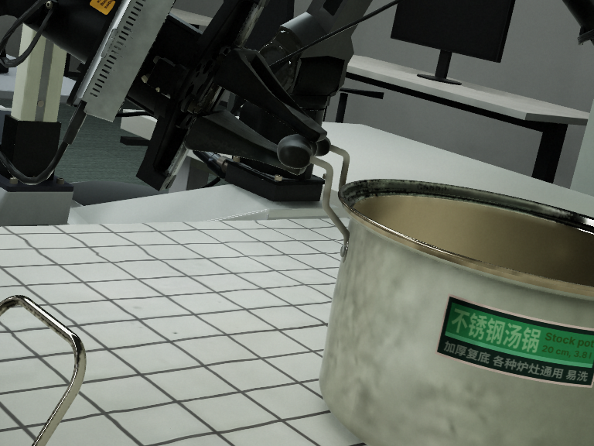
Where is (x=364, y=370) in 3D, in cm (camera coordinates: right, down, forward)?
(3.8, 8.2, 54.2)

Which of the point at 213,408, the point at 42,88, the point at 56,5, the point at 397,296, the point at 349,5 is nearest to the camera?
the point at 397,296

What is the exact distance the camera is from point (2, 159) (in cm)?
61.8

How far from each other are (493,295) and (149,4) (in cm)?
24.0

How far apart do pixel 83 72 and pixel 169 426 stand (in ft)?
0.658

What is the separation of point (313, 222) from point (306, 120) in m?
0.468

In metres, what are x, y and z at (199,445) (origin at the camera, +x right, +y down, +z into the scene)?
(-0.051, 0.117, 0.514)

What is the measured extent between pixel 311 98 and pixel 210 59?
18.44 inches

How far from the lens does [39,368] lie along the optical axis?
1.865 ft

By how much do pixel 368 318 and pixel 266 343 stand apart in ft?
0.517

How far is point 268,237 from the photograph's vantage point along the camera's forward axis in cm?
96.9

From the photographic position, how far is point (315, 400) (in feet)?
1.975

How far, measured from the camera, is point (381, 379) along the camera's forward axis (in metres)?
0.532

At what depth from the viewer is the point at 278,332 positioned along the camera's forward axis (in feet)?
2.321

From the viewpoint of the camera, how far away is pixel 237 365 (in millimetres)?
632

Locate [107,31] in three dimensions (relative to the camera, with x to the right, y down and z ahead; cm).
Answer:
(-10.5, -10.6, 54.0)

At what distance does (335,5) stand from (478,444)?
2.038 ft

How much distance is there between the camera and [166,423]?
0.533 m

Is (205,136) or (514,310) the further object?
(205,136)

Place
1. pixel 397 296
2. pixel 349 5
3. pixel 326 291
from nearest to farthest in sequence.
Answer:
pixel 397 296
pixel 326 291
pixel 349 5

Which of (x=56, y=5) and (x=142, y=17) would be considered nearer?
(x=142, y=17)

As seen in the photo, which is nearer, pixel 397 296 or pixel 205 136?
pixel 397 296

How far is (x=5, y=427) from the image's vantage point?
49.4 cm
